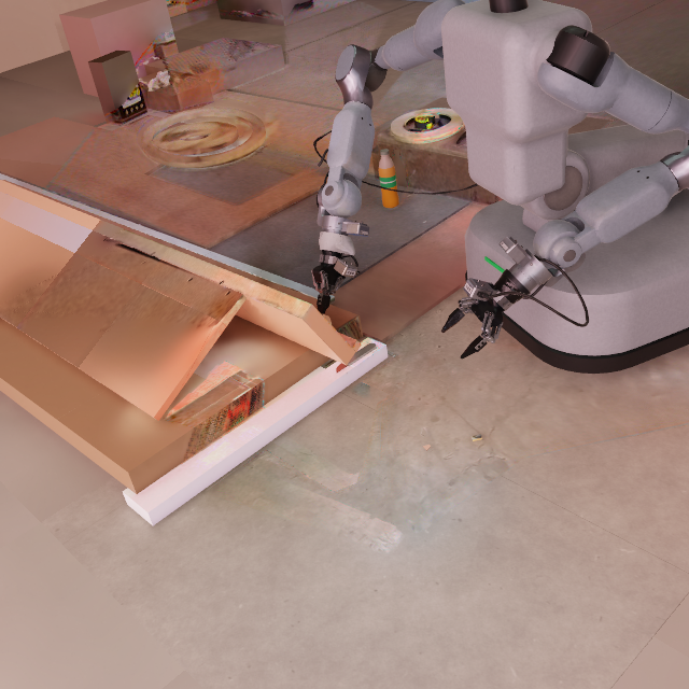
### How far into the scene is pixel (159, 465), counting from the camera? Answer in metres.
1.79 meters.

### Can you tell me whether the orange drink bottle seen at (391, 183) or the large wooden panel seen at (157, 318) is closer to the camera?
The large wooden panel.

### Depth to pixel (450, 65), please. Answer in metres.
1.78 meters.

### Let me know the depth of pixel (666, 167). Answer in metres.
1.63 meters.

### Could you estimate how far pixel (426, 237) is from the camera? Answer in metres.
2.61 meters.

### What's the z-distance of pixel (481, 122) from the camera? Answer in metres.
1.75 meters.

